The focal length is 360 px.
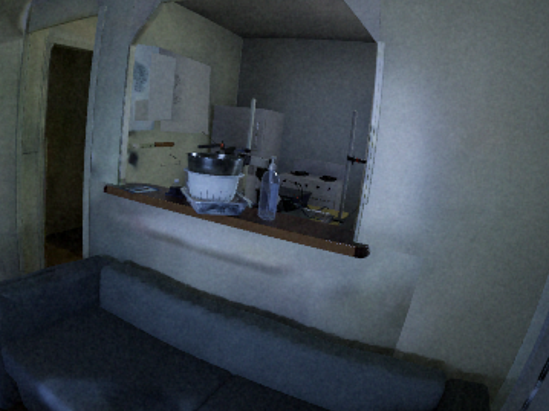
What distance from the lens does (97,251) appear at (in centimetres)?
192.5

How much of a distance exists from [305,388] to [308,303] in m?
0.358

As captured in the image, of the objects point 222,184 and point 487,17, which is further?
point 222,184

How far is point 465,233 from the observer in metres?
1.211

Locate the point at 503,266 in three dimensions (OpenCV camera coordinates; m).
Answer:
(0.869, 0.233, 1.168)

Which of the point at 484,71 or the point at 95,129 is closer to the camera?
the point at 484,71

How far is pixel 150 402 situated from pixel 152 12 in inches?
68.85

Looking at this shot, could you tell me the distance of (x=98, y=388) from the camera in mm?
1125

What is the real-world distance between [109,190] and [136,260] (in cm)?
40.4

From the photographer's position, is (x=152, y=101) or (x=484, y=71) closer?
(x=484, y=71)

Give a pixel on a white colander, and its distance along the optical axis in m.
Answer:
(201, 190), 1.485 m

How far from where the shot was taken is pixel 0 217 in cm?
212.1

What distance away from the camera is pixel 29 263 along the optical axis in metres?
2.441

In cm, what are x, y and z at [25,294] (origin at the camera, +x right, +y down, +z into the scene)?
(-106.7, 41.0, 127.6)

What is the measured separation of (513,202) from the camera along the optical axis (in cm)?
112.8

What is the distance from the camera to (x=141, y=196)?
5.425 feet

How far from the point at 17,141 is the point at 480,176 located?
2795 mm

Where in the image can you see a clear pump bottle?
(272, 185)

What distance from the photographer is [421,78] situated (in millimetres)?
1185
